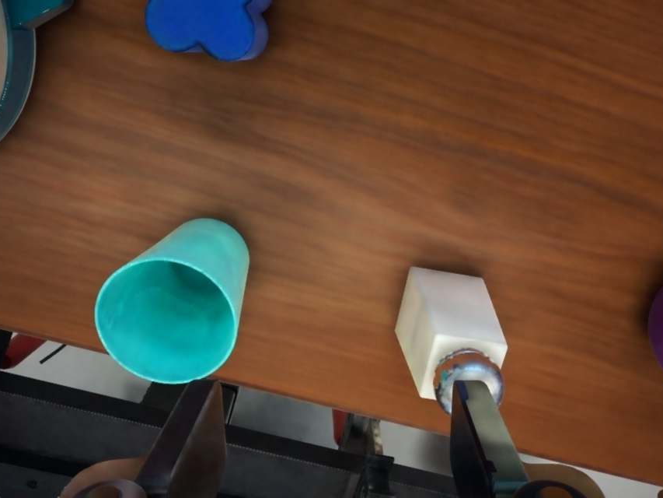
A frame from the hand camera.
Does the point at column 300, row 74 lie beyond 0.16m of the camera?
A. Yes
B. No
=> A.
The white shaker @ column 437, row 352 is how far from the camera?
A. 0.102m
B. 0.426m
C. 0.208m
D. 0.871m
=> C.
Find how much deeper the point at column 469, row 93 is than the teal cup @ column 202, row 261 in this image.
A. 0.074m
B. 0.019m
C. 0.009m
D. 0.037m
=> D.
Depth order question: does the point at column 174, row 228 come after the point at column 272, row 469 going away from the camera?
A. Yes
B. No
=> B.
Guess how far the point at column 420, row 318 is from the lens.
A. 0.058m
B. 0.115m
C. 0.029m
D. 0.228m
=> D.
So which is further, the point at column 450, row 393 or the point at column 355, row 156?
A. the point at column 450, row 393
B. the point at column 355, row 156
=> B.
